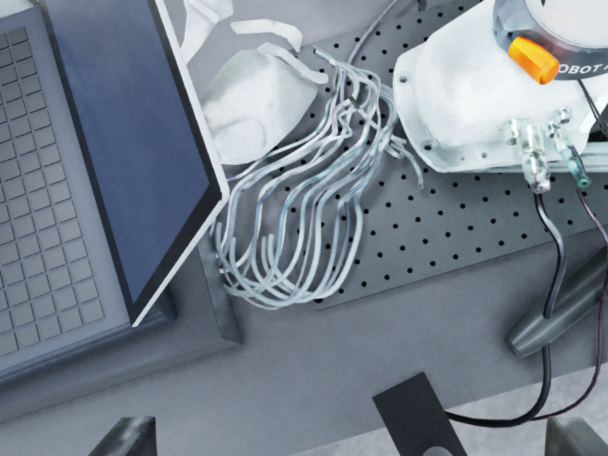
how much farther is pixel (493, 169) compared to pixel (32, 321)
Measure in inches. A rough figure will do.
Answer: 4 inches
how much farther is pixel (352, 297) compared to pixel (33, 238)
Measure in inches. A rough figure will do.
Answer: 3 inches
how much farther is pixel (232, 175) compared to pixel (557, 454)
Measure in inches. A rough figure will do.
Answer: 21 inches
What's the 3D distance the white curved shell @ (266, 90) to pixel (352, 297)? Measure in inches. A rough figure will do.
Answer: 9 inches
